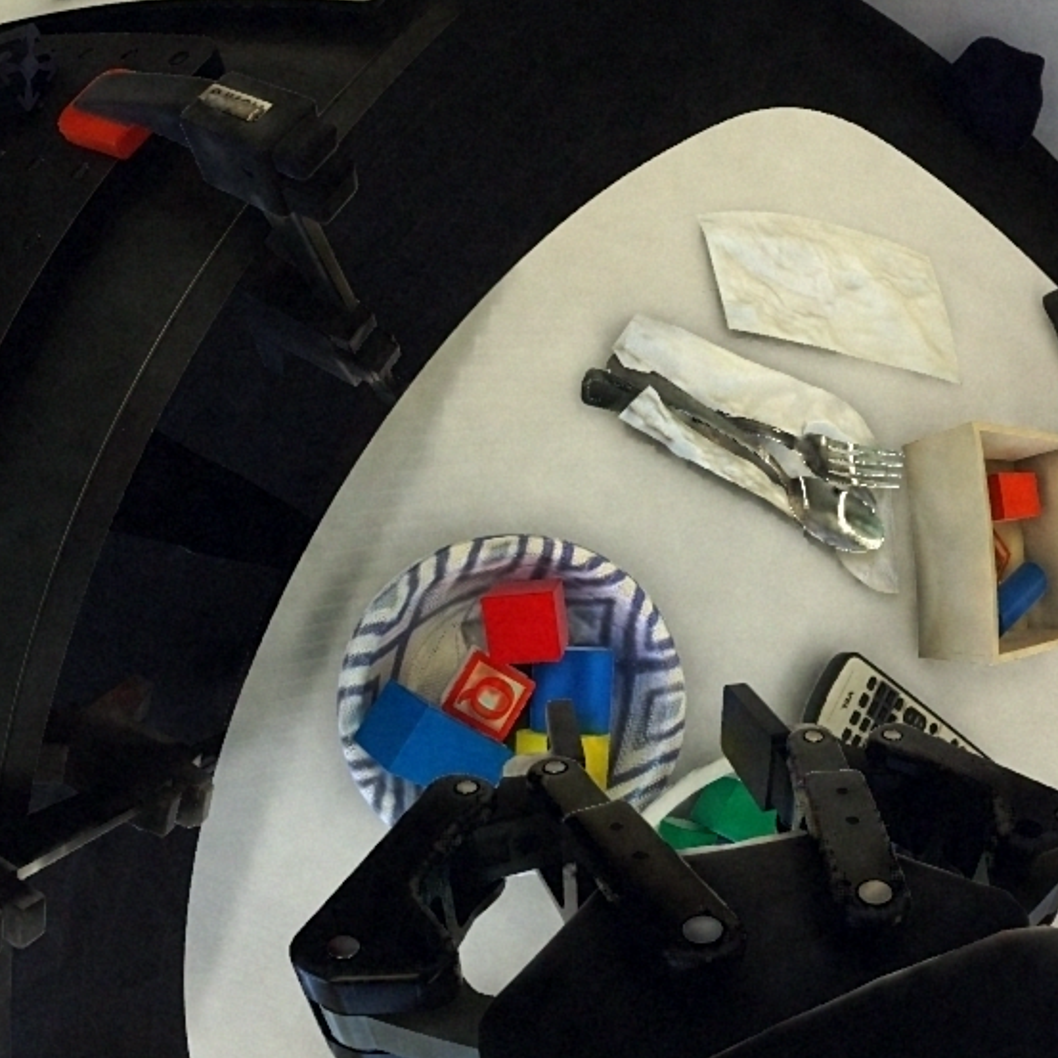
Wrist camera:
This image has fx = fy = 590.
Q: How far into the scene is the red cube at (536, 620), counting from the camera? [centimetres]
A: Approx. 23.6 centimetres
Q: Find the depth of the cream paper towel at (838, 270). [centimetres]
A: Approx. 32.1 centimetres
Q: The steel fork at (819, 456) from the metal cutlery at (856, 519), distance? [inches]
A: Approx. 1.6 inches
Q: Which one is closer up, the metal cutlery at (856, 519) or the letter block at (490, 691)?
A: The letter block
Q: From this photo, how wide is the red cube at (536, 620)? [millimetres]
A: Approx. 35 millimetres
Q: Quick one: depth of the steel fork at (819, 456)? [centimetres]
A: Approx. 30.5 centimetres
